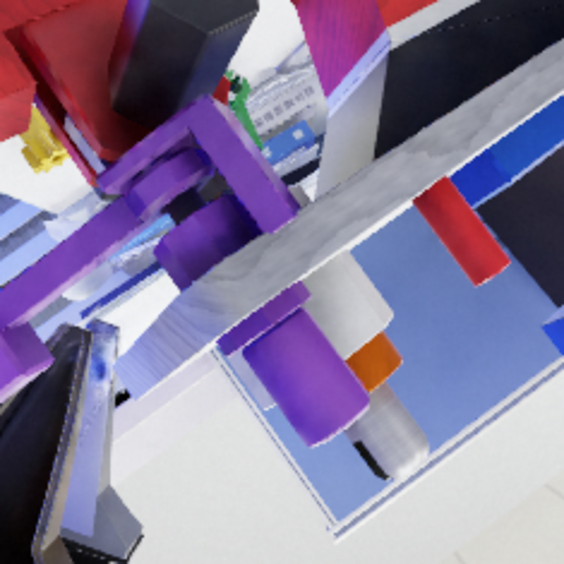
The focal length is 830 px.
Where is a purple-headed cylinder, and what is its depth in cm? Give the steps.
Pixel: (294, 358)
Edges: (271, 327), (344, 429)
Apparent size = √((344 − 271)² + (429 − 327)²) = 125 px
True size ≈ 2.2 cm
Depth = focal length × true size ÷ apparent size = 830 × 2.2 ÷ 125 = 14.6 cm
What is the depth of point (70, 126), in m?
0.180
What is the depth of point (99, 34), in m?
0.178
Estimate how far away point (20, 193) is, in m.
0.650
